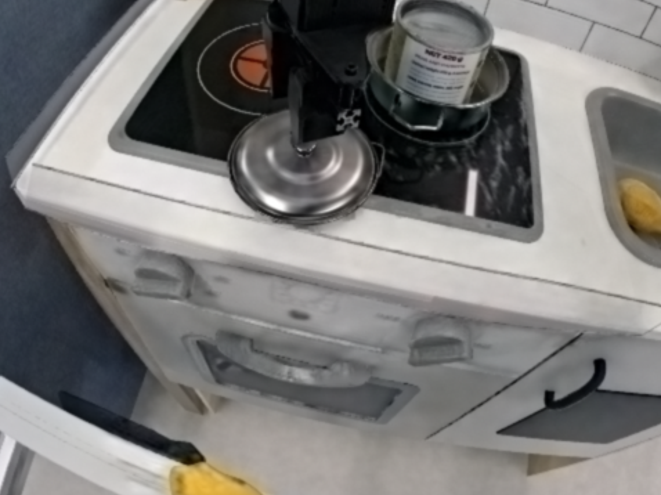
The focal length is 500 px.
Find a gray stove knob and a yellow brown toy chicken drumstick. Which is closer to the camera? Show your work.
Gray stove knob: at (427, 340), depth ≈ 29.3 cm
Yellow brown toy chicken drumstick: at (650, 215), depth ≈ 36.4 cm
Compare the depths: 29.3 < 36.4
Closer: gray stove knob
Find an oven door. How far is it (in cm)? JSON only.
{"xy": [318, 361], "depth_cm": 39.5}
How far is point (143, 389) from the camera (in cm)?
81.8
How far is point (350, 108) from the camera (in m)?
0.21
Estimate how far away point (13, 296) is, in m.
0.45
